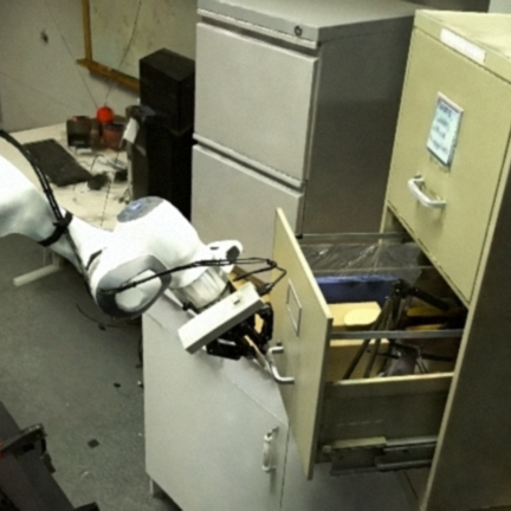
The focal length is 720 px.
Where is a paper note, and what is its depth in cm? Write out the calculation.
Position in the image: (438, 150)
Edges: (435, 158), (448, 107)
Apparent size = √((448 - 435)² + (158 - 107)²) = 53 px
Actual size ≈ 7.7 cm
Depth = focal length · actual size / apparent size = 720 · 7.7 / 53 = 104.6 cm
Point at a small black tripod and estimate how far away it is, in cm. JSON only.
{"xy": [400, 289], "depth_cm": 118.1}
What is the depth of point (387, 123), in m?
1.749
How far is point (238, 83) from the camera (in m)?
1.647
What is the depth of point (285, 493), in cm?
172.5
